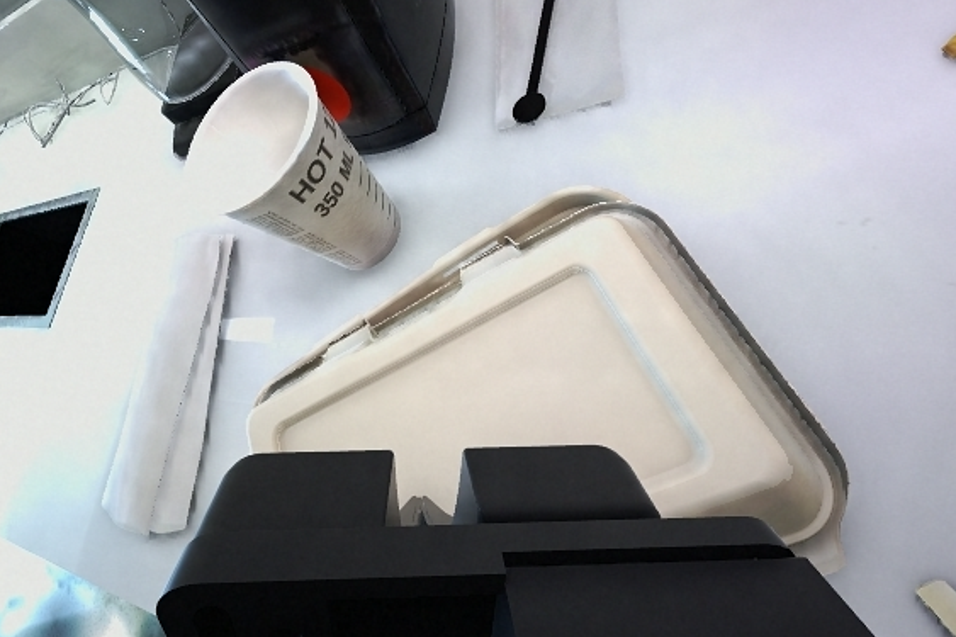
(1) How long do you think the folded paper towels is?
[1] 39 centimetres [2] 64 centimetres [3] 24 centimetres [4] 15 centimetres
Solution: 3
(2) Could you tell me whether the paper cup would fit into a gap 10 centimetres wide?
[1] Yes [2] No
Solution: 1
